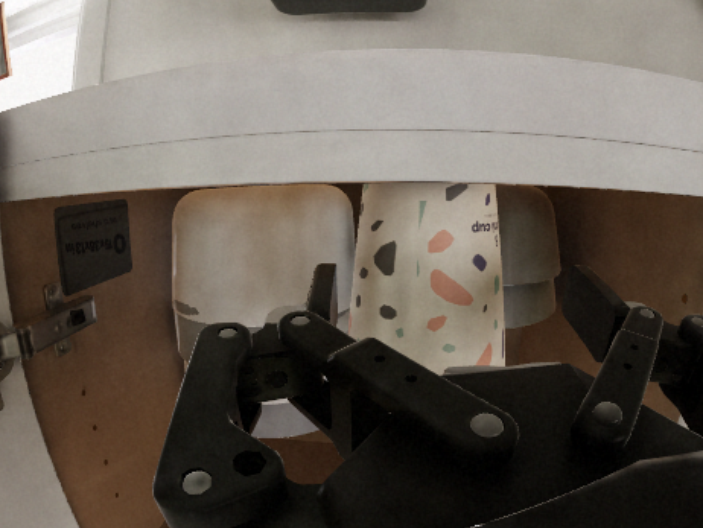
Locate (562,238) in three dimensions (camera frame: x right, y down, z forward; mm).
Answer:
(180, -22, 336)

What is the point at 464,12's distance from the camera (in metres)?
0.448

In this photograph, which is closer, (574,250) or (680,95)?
(680,95)

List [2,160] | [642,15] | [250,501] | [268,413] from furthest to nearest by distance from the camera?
[642,15], [268,413], [2,160], [250,501]

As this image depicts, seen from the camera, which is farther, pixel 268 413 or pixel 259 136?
pixel 268 413

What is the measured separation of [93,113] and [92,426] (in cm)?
21.9

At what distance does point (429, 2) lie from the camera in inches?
17.76

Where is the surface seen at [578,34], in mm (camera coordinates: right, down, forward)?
(285, -290, 433)

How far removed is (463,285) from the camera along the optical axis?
0.536ft

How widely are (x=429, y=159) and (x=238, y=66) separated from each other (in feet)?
0.273

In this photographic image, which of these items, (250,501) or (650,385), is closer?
(250,501)

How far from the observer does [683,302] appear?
16.2cm

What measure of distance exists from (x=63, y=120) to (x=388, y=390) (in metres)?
0.193

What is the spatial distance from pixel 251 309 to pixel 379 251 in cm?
16.9

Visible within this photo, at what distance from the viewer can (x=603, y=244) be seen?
25.6cm

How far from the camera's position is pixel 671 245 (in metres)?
0.174

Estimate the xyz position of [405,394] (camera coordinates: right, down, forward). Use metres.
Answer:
(0.010, 0.024, 0.076)

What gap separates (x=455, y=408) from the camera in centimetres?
7.2

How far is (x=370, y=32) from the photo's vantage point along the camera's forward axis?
468 mm

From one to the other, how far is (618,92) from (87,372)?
1.139 feet

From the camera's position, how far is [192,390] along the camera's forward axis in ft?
0.272

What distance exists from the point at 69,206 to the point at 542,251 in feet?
1.090

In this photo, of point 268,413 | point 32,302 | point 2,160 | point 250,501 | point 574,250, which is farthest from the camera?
point 268,413
